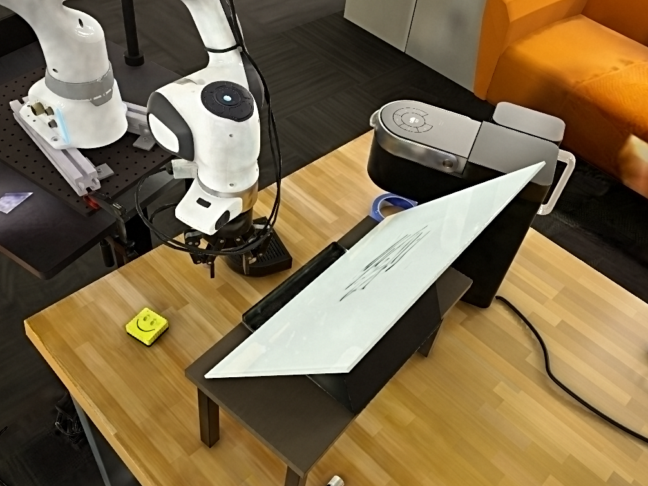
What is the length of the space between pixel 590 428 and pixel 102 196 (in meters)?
0.954

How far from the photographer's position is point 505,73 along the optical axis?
2547 millimetres

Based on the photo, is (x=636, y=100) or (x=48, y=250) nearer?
(x=48, y=250)

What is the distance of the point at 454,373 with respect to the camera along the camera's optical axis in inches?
41.00

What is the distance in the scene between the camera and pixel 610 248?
2383mm

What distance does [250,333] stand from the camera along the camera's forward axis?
32.14 inches

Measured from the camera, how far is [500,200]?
70.4cm

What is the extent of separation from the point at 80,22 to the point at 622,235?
2.148 metres

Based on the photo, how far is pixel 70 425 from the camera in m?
1.641

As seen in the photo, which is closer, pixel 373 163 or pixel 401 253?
pixel 401 253

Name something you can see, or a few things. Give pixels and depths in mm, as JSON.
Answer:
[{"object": "whiteboard", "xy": [371, 290], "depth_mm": 678}, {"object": "drip tray", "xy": [237, 267], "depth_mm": 1123}, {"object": "yellow block", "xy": [145, 323], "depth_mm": 1018}, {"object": "water tank", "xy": [571, 161], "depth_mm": 1045}]

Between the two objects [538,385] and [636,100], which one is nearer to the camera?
[538,385]

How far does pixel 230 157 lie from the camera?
31.83 inches

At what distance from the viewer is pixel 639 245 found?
2414mm

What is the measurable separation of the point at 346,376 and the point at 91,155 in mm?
827

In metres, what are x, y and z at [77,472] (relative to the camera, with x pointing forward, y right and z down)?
(1.581, -0.638, 0.594)

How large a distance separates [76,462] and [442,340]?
3.536ft

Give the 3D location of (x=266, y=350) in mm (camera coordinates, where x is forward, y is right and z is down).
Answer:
(703, -66, 124)
